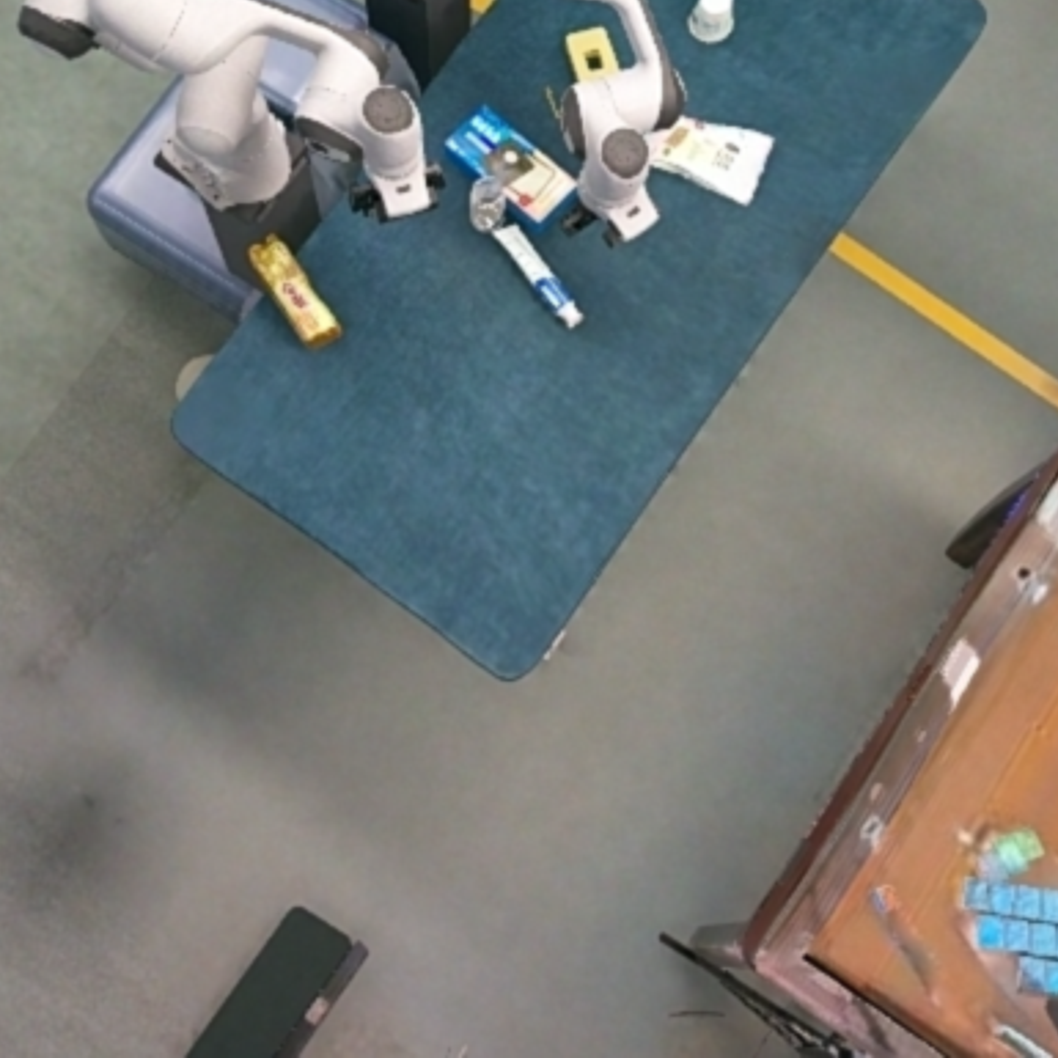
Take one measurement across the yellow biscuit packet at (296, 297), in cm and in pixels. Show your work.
Real size ≈ 20.3 cm
Endpoints: (260, 244), (327, 343)
Size in pixels = √((327 − 260)² + (343 − 244)²) = 120 px
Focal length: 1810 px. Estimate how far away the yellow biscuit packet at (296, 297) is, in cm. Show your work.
Distance from the camera = focal length × real size ÷ size in pixels = 1810 × 20.3 ÷ 120 = 306.2 cm
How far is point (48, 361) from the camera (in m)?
3.79
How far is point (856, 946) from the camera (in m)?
2.69
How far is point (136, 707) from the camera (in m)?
3.58
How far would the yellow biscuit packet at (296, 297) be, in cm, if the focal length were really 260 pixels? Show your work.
Distance from the camera = focal length × real size ÷ size in pixels = 260 × 20.3 ÷ 120 = 44.0 cm
